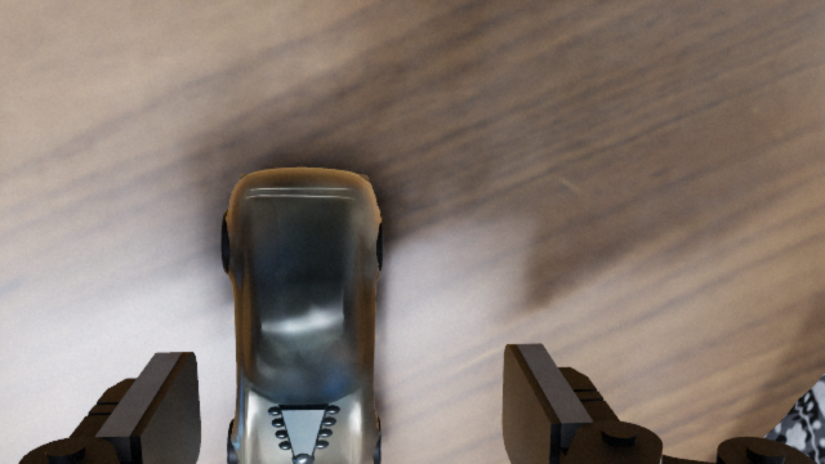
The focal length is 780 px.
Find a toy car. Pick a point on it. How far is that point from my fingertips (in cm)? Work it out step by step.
Where the fingertips would meet: pixel (353, 397), depth ≈ 15.3 cm
Toy car: pixel (295, 338), depth ≈ 16.6 cm
Forward = object depth - fingertip depth = 16.6 - 15.3 = 1.3 cm
Right of the fingertips ≈ -1.3 cm
Down from the fingertips ≈ -1.0 cm
Distance = sqrt(forward^2 + right^2 + down^2) = sqrt(1.3^2 + (-1.3)^2 + (-1.0)^2) = 2.1 cm
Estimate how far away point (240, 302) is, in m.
0.170
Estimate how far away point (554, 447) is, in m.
0.119
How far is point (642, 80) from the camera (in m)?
0.184
